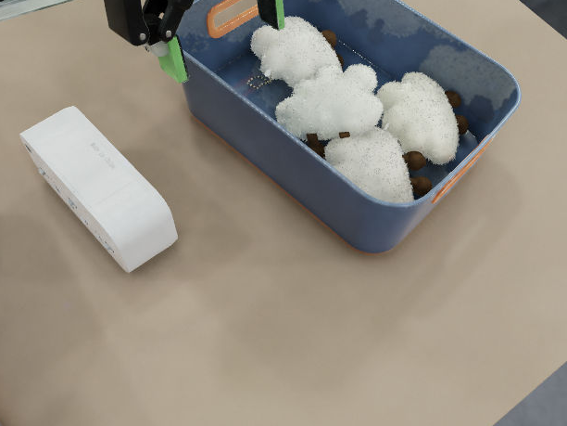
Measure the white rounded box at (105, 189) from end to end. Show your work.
True size: about 13.8 cm
Endpoints: (44, 119), (159, 252)
Apparent size = sqrt((159 - 44)^2 + (252 - 119)^2) = 176 px
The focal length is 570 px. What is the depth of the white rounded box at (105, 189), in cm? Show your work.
Distance = focal length * true size / apparent size = 570 * 13.8 / 176 = 44.7 cm
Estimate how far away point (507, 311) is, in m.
0.48
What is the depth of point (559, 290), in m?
0.50
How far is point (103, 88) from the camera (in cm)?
56.3
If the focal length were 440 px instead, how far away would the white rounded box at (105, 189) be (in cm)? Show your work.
Distance = focal length * true size / apparent size = 440 * 13.8 / 176 = 34.5 cm
